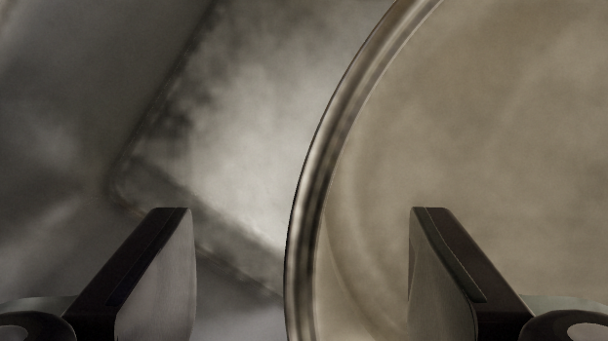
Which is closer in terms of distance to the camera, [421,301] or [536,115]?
[421,301]

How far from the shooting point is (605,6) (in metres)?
0.128

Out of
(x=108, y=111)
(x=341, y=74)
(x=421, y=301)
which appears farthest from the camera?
(x=341, y=74)

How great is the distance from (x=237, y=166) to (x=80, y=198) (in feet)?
0.124

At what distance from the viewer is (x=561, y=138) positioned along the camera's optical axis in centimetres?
13.6

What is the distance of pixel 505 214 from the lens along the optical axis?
14.1 cm

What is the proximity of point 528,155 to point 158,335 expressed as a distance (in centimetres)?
10.4

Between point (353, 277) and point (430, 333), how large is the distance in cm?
6.8

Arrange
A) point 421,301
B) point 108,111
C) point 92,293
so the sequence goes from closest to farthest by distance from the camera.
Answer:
point 92,293
point 421,301
point 108,111

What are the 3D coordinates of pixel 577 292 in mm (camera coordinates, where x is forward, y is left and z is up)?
(147, -73, -33)

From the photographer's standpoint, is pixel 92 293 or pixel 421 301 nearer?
pixel 92 293

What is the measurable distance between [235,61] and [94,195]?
0.156 feet

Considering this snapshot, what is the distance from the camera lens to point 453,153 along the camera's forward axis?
0.451 ft

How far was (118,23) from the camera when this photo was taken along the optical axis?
9.3cm

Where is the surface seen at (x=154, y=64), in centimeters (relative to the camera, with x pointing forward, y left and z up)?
(12.0, 3.3, 2.3)

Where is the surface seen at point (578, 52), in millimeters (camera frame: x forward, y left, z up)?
(131, -65, 28)

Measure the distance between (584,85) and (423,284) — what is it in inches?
3.27

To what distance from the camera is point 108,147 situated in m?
0.127

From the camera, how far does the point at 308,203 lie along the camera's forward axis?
7.7 centimetres

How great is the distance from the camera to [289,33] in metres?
0.131

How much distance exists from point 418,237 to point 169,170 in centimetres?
7.7

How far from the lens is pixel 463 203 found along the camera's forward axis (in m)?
0.141
